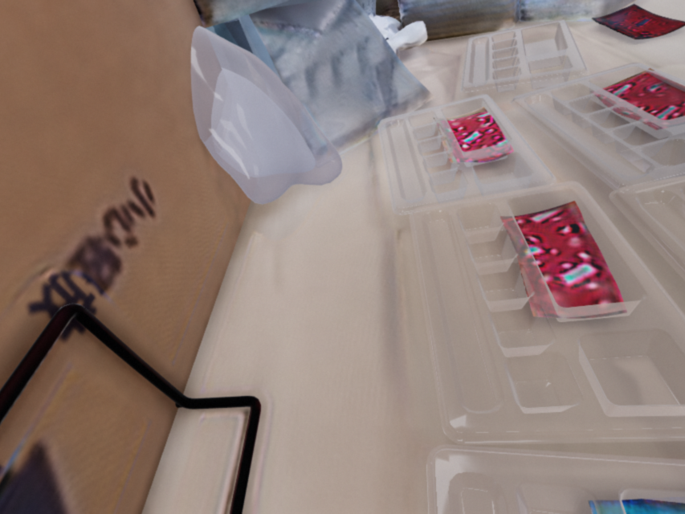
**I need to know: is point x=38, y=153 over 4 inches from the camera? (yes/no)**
yes

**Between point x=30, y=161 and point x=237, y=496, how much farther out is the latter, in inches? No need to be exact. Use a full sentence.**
Point x=237, y=496 is farther from the camera than point x=30, y=161 by 1 inch.

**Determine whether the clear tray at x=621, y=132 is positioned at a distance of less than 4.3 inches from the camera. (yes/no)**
no

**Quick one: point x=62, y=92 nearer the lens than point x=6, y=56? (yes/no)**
no

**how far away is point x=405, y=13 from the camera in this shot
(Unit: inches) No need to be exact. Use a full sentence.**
The distance from the camera to point x=405, y=13 comes out to 21 inches.

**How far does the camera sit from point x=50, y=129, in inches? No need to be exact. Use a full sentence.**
The estimated depth of point x=50, y=129 from the camera is 6 inches.

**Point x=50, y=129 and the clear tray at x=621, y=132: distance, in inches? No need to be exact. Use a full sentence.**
The direct distance between point x=50, y=129 and the clear tray at x=621, y=132 works out to 13 inches.

